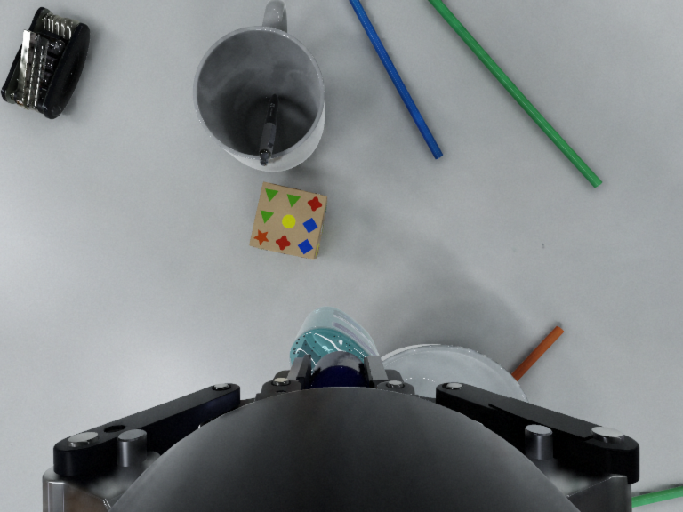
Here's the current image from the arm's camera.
the green stick at 552,137 position wrt fingertips (cm; positive means left and down and forward) ... [-19.4, -15.9, 22.2]
the blue cylinder left/right of gripper ... right
delta to the colourful patterned cube (gripper frame) (cm; count left and down and forward as positive) ... [4.9, -8.6, 17.1]
claw tip to the orange stick at 530,360 distance (cm) ... 28.6
